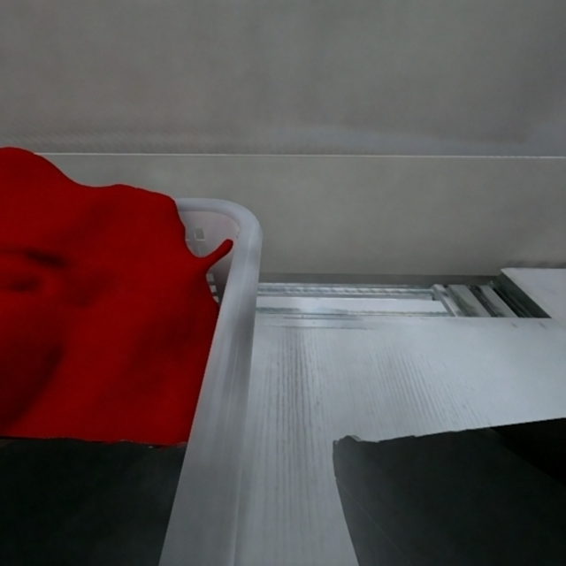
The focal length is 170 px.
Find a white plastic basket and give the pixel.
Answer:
(200,490)

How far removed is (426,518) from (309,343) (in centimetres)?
14.5

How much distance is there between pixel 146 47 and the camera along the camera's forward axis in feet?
0.378

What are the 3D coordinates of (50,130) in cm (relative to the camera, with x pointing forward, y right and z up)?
(15.1, -20.2, 13.3)

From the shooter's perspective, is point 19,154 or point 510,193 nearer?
point 19,154

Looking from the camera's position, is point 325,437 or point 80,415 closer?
point 80,415

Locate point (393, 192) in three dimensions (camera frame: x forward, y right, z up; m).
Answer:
(0.176, 0.113, 0.092)

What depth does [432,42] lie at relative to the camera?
0.112 m

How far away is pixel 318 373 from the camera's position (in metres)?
0.149

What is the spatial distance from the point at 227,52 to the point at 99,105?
0.367 feet

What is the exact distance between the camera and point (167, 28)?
10.9 cm

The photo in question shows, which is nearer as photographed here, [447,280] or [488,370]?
[488,370]

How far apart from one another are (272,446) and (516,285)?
33.8 cm

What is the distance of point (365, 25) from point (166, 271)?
0.635 ft

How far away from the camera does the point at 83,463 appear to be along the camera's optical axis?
2.6 cm

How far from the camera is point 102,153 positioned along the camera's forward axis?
16.3 cm

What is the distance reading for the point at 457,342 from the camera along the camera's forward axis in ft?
0.547

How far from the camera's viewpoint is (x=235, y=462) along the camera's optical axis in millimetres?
39
